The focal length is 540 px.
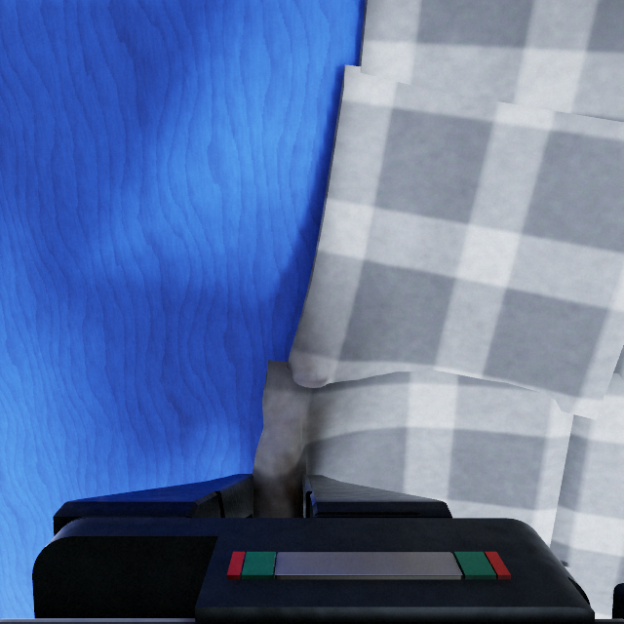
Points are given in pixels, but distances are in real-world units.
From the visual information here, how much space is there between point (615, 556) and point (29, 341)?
22.8cm

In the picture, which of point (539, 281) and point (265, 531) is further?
point (539, 281)

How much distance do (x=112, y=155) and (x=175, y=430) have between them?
10.7 cm

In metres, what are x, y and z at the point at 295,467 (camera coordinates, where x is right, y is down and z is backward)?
(-0.004, 0.042, -0.144)

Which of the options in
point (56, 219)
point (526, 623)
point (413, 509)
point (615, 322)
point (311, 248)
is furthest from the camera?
point (56, 219)

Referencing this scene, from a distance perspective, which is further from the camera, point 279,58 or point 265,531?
point 279,58

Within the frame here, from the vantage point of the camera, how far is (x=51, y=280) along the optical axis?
8.27 inches

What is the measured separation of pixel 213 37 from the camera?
155 mm

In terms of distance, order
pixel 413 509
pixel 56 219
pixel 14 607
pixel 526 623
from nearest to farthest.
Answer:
pixel 526 623
pixel 413 509
pixel 56 219
pixel 14 607

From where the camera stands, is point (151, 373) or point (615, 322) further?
point (151, 373)

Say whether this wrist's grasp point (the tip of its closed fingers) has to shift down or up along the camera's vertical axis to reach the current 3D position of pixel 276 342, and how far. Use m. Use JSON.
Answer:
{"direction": "up", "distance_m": 0.045}

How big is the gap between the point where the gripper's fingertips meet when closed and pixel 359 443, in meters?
0.028

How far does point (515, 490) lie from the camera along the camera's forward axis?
16.2cm

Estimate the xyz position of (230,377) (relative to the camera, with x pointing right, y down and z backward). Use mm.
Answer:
(-30, 24, -198)

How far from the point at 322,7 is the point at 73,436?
19.8 cm

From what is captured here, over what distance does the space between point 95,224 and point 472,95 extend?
5.27 inches

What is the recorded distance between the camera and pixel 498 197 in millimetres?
138

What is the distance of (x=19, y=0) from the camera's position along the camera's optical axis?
172 millimetres

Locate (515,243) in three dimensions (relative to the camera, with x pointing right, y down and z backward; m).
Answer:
(0.053, -0.018, -0.140)

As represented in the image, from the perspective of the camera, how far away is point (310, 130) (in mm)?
156

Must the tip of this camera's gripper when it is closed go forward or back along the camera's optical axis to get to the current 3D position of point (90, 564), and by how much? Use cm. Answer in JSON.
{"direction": "back", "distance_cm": 8.2}

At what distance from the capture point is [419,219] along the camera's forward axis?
0.145 m

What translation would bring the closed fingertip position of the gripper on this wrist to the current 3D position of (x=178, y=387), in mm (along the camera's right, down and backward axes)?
(-43, -26, -53)

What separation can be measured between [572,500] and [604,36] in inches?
4.95

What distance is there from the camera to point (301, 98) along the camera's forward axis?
0.153 metres

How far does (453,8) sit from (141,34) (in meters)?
0.092

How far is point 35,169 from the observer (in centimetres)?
19.3
